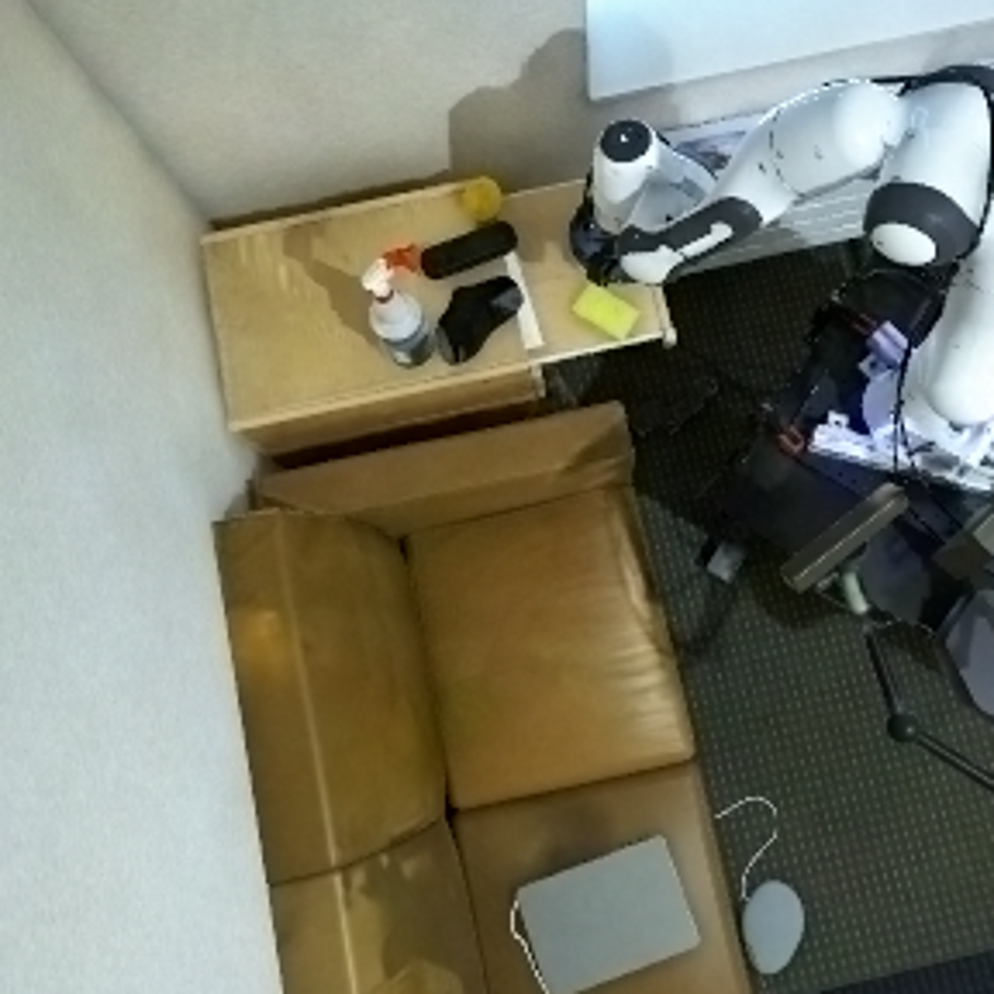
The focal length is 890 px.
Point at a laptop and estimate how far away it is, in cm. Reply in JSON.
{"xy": [647, 916], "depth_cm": 168.0}
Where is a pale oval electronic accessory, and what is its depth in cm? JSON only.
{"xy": [781, 923], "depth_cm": 209.8}
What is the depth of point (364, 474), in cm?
162.8
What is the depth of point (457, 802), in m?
1.784
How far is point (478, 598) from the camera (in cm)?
182.0
